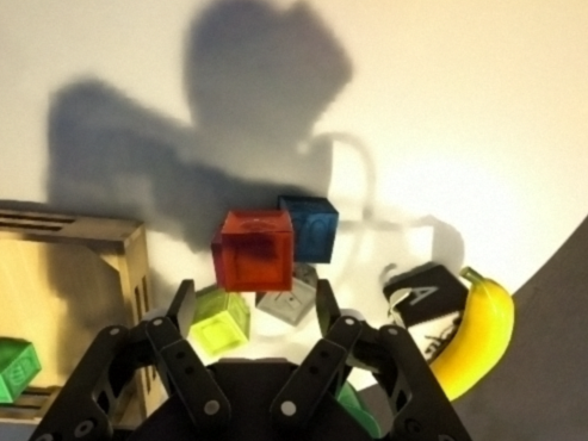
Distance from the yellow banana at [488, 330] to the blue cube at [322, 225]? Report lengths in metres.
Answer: 0.174
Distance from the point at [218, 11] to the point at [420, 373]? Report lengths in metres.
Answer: 0.294
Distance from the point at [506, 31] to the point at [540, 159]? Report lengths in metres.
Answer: 0.131
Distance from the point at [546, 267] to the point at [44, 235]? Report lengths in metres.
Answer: 1.710
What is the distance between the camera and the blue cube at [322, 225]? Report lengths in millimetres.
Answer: 262
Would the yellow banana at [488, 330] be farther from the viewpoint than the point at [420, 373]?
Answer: yes
